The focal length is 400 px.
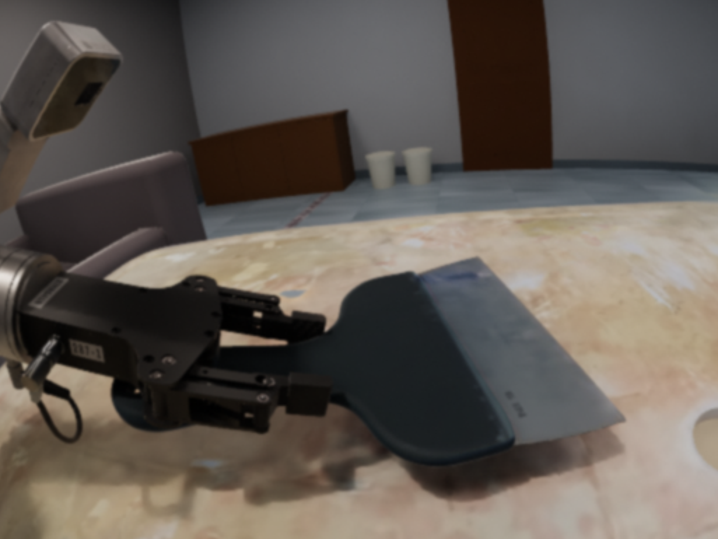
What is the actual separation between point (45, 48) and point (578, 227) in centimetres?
48.5

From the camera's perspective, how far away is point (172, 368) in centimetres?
13.9

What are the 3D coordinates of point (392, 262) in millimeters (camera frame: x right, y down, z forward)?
(34, -7, 400)

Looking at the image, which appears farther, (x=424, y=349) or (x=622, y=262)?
(x=622, y=262)

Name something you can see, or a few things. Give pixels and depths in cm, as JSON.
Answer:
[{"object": "black scraper", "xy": [410, 380], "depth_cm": 17.6}]

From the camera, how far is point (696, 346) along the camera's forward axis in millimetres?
201

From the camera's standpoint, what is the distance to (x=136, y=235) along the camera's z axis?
45.85 inches

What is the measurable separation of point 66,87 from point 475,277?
0.821ft

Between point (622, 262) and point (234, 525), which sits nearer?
point (234, 525)

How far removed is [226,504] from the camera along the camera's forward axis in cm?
17.3

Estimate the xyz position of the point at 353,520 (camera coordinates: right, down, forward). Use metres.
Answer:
(-0.005, 0.116, 0.159)

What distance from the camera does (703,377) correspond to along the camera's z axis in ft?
0.579

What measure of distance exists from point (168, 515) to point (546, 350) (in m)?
0.220

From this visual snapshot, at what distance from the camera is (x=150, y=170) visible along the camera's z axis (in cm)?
116.0

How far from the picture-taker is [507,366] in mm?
183

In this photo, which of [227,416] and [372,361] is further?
[372,361]

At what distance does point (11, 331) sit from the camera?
131 millimetres

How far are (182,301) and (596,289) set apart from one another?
307 millimetres
